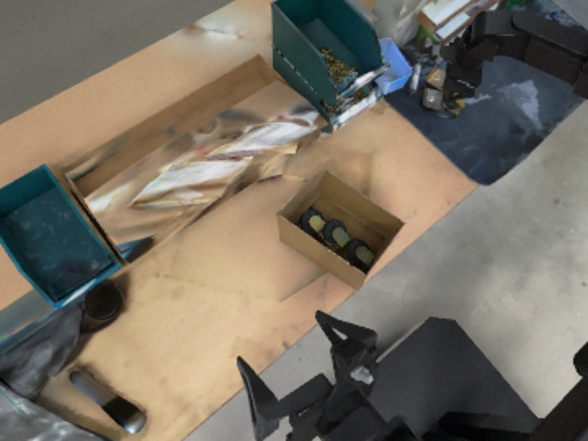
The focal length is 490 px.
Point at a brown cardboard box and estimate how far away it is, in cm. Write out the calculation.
Pixel: (348, 203)
Edge pixels: (290, 196), (381, 257)
Size in the image = √((381 − 290)² + (257 − 196)²) = 110 px
Real size ≈ 21.6 cm
Depth = focal length × real size ÷ size in the image = 490 × 21.6 ÷ 110 = 96.2 cm
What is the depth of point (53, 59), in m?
2.242
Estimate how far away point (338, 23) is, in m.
1.017
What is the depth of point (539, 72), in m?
1.233
